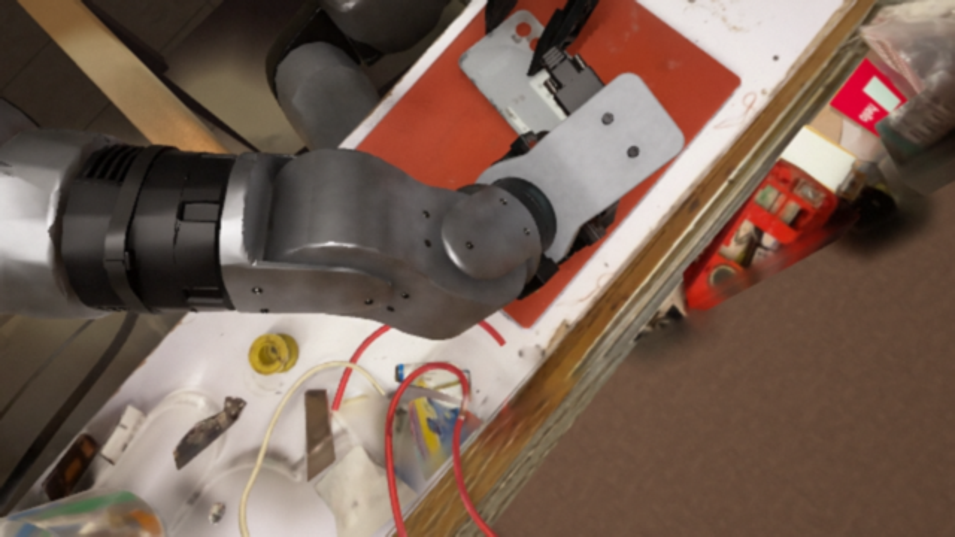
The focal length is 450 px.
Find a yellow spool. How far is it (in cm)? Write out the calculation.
Pixel: (281, 360)
Edge pixels: (273, 334), (273, 374)
Apparent span = 374 − 334 = 40 px
Physical span ≈ 3.0 cm
Distance from the camera = focal length × physical span ÷ apparent span = 450 × 3.0 ÷ 40 = 33.8 cm
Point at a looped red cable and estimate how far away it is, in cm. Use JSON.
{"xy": [408, 381], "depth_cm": 32.0}
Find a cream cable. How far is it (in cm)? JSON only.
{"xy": [257, 469], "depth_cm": 30.0}
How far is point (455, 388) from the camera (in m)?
0.331
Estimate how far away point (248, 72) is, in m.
0.759
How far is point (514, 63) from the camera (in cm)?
35.8
